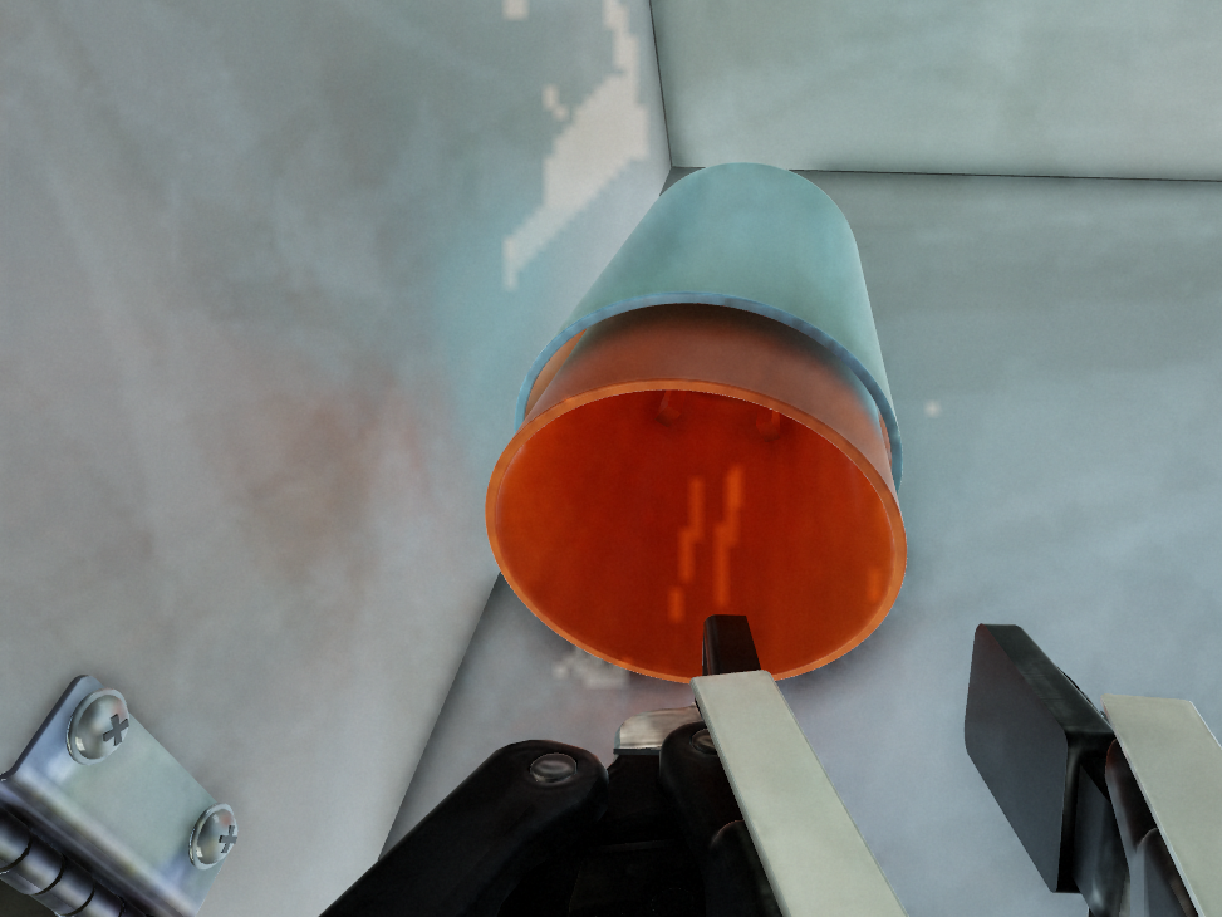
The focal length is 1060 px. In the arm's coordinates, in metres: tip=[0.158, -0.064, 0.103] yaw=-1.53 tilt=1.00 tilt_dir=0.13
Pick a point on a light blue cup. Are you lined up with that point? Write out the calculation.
Light blue cup: at (737, 244)
Going straight down, the gripper lands at: (855, 795)
Gap right in the picture ~ -0.015 m
Gap up in the picture ~ 0.082 m
Picture right, in the arm's axes = (cos(yaw), sin(yaw)) = (cos(-1.53), sin(-1.53)) = (0.041, -0.999)
Picture up, in the arm's axes = (-sin(yaw), cos(yaw)) = (0.999, 0.041)
Move = gap right * picture right + gap up * picture up = -0.015 * (0.041, -0.999) + 0.082 * (0.999, 0.041) = (0.081, 0.018) m
Target = tip + move = (0.158, -0.064) + (0.081, 0.018) = (0.239, -0.046) m
Distance to move = sqrt(0.081**2 + 0.018**2) = 0.083 m
Lined up (within 0.02 m)? 0.083 >= 0.02, so no
